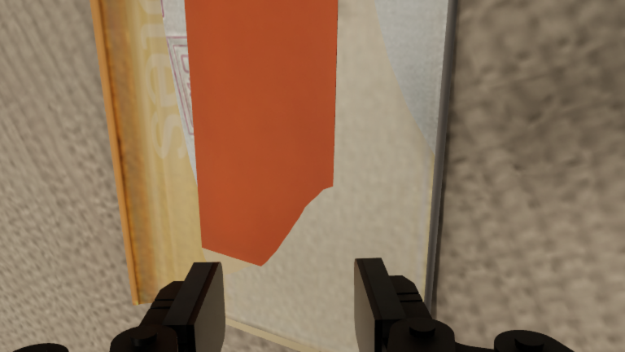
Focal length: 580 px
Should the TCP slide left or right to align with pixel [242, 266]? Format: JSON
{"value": "left"}

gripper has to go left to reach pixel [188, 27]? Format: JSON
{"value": true}

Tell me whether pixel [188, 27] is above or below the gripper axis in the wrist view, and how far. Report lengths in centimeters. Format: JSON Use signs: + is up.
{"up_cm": 7.0}

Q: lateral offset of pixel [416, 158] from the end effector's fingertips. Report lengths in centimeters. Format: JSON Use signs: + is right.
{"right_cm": 4.4}

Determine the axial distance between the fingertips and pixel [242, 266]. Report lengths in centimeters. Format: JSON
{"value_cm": 10.8}

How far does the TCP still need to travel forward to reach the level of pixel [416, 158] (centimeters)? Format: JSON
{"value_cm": 6.1}

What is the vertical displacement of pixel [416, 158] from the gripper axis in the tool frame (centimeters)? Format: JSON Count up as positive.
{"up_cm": 2.5}

